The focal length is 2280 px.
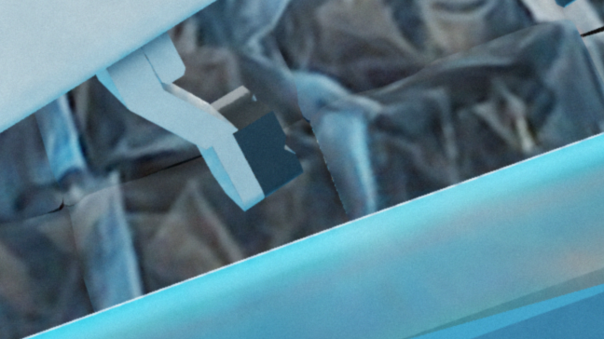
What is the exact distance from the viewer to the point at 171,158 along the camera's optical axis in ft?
1.830

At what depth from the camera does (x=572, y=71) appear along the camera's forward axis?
1.808ft

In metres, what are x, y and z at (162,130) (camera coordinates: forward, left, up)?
(0.560, 0.034, 0.010)

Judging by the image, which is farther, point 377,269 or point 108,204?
point 108,204

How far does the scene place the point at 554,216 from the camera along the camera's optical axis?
283mm

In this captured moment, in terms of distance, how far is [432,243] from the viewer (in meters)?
0.284

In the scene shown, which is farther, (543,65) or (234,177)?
(543,65)

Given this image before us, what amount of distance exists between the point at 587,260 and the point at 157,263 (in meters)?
0.270

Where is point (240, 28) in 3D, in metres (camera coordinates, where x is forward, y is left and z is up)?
(0.574, 0.015, 0.036)

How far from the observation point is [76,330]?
0.937ft

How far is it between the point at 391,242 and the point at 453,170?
0.255 metres

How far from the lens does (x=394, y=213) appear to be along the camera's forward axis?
28.7 centimetres

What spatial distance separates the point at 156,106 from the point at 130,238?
10.6cm

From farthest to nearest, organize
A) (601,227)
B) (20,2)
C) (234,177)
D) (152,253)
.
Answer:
(152,253)
(234,177)
(20,2)
(601,227)

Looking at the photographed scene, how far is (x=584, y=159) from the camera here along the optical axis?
28.7 cm

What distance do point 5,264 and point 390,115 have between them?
0.099m

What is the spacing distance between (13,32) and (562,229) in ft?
0.542

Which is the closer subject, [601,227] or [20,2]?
[601,227]

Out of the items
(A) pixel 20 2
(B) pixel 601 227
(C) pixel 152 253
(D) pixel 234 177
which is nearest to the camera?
(B) pixel 601 227

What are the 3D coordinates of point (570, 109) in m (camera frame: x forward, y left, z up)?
(0.544, -0.064, 0.014)

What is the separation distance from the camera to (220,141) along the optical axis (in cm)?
45.2

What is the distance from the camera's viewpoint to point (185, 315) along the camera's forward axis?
0.933ft

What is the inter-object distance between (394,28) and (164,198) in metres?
0.072
